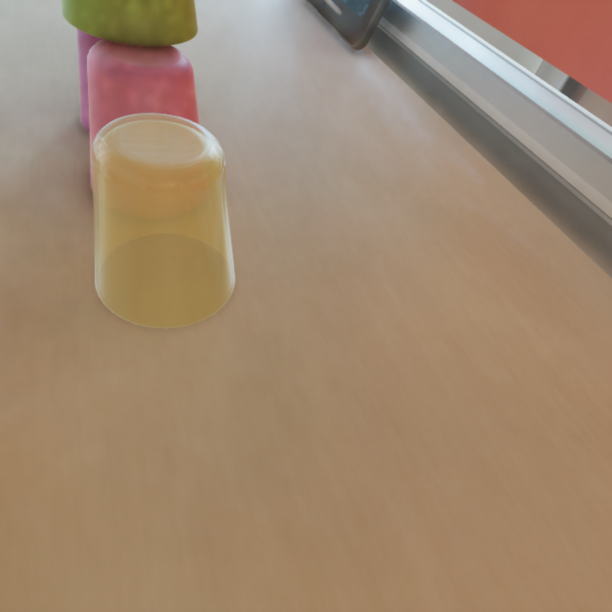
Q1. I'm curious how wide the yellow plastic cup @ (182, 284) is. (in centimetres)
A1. 6.0 centimetres.

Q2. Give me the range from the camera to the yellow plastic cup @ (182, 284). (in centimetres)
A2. 20.3 centimetres.

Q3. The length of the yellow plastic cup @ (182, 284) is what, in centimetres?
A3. 10.0 centimetres.

